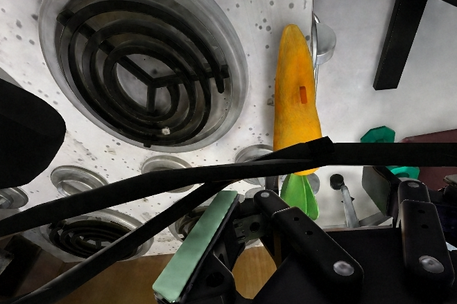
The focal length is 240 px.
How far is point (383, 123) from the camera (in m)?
0.916
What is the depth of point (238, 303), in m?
0.079
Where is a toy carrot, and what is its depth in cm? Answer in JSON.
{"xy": [295, 106], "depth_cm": 16.6}
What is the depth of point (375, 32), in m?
0.685
